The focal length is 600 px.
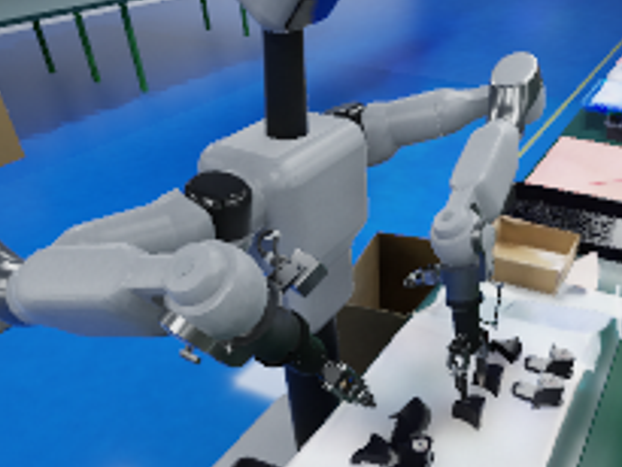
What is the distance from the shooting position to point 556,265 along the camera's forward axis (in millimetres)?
1492

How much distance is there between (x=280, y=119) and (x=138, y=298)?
520 millimetres

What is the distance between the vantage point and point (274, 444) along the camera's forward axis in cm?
166.2

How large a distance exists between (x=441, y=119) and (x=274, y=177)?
0.39 meters

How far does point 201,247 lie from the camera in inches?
23.46

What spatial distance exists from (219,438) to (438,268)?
134.8cm

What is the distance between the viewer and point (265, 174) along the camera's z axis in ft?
3.31

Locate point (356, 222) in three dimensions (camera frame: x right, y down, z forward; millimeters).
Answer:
(99, -14, 1205)

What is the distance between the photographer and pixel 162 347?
2548 mm

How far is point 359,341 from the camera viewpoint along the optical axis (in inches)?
67.05

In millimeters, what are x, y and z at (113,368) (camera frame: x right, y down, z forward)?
(-745, 548, 2454)

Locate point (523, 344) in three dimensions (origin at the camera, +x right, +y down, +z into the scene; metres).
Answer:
(0.467, 0.239, 1.225)

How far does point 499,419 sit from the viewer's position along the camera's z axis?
1036 millimetres

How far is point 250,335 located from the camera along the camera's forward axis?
637 mm

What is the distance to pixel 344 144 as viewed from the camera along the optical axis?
3.678 ft

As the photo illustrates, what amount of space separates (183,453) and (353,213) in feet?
4.10
